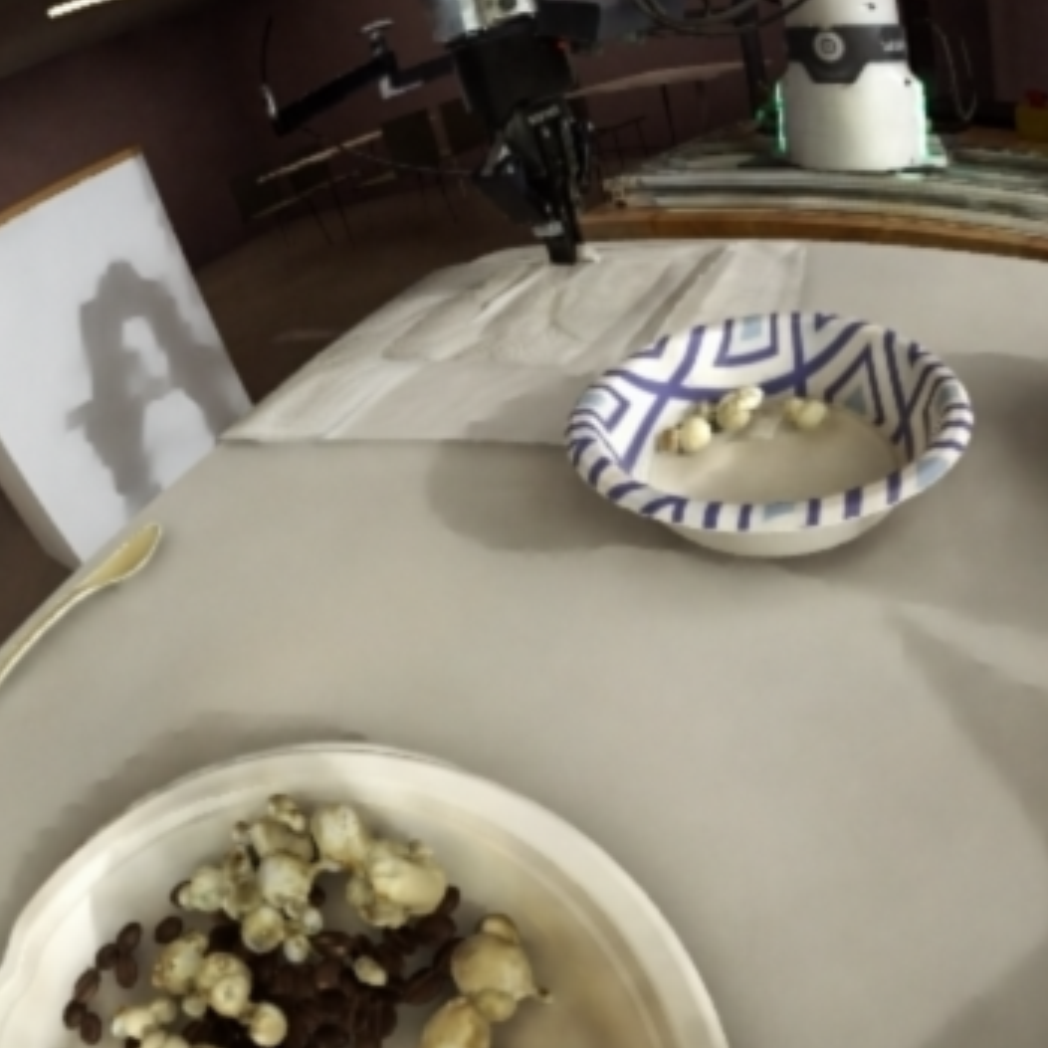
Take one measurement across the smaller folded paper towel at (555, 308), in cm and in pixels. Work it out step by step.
Physical size ~ 19.9 cm
Endpoints: (382, 356), (665, 279)
Apparent size = sqrt((665 - 382)**2 + (356 - 279)**2) = 293 px
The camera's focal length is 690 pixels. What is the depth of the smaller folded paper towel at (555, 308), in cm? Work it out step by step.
Distance from the camera = focal length * physical size / apparent size = 690 * 19.9 / 293 = 46.9 cm
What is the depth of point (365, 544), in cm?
29.0
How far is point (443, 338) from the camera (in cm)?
44.1
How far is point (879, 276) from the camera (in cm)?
39.8
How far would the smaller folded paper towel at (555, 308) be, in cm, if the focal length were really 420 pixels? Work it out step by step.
Distance from the camera = focal length * physical size / apparent size = 420 * 19.9 / 293 = 28.5 cm
